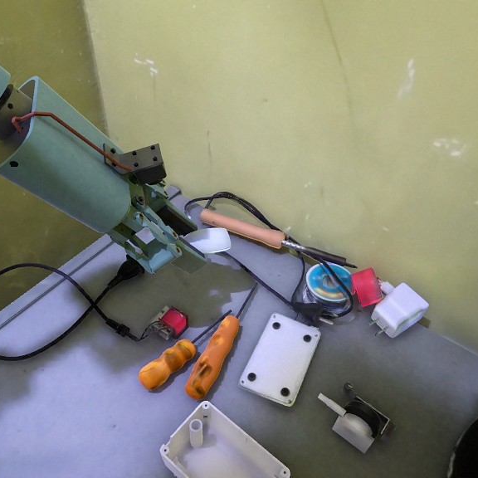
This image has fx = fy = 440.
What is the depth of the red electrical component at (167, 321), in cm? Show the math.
Actual size ~ 3.4 cm
Opposite edges: (158, 312), (181, 334)
Apparent size = sqrt((181 - 158)**2 + (334 - 312)**2) = 32 px
Depth = focal length * actual size / apparent size = 440 * 3.4 / 32 = 46.8 cm
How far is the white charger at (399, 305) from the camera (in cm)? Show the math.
Actual size ~ 6.1 cm
Opposite edges: (392, 337), (404, 283)
Apparent size = sqrt((404 - 392)**2 + (337 - 283)**2) = 55 px
Depth = focal length * actual size / apparent size = 440 * 6.1 / 55 = 48.8 cm
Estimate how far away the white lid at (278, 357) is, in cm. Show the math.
Actual size ~ 5.7 cm
Opposite edges: (254, 348), (307, 369)
Apparent size = sqrt((307 - 254)**2 + (369 - 348)**2) = 57 px
Depth = focal length * actual size / apparent size = 440 * 5.7 / 57 = 44.0 cm
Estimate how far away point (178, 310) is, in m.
0.47
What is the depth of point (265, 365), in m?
0.45
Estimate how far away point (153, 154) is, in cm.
36.8
